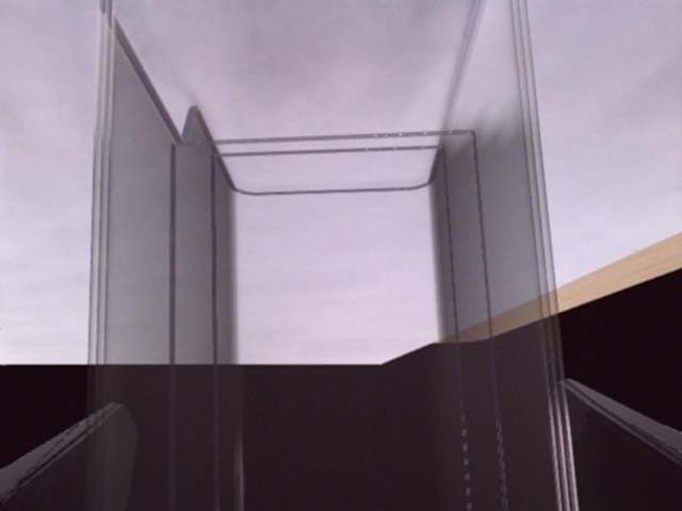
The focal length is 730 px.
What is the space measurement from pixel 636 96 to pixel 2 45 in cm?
14.1

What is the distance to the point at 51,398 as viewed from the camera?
1289 millimetres

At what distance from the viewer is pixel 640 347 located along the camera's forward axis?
1.45 metres

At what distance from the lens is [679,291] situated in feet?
4.41

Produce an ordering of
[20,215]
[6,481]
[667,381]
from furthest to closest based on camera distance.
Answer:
1. [667,381]
2. [20,215]
3. [6,481]

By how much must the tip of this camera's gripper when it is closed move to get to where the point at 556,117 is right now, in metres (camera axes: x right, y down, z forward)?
(0.055, -0.061, 0.039)

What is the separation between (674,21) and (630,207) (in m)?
0.12

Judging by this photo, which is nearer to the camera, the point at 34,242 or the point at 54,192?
the point at 54,192

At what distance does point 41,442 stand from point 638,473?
1.31 m

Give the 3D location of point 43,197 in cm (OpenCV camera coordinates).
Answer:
(-9.3, -1.8, 22.8)

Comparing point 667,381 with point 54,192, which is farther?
point 667,381

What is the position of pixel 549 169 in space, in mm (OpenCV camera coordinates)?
(62, -26, 218)

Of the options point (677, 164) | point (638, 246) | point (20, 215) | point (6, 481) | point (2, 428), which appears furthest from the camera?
point (2, 428)

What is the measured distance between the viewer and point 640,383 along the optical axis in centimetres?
144.2

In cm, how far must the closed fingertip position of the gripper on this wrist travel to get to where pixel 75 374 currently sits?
128.3

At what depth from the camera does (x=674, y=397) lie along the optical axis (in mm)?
1346

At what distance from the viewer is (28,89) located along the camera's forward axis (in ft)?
0.53

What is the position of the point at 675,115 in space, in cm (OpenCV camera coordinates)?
(8.5, -3.6, 18.4)

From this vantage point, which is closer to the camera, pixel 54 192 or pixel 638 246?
pixel 54 192

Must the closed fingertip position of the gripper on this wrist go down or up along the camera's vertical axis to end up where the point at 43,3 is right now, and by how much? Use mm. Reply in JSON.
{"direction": "up", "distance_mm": 71}

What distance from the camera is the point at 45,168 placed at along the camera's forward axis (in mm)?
206

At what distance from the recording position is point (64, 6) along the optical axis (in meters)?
0.13

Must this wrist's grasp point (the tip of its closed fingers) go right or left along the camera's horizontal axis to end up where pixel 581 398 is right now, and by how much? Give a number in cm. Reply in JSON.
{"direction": "right", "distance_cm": 4.4}

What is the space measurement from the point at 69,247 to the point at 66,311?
0.13m

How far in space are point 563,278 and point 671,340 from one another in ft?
3.70

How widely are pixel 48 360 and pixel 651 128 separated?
52.3 cm

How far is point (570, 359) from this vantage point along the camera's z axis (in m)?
1.48
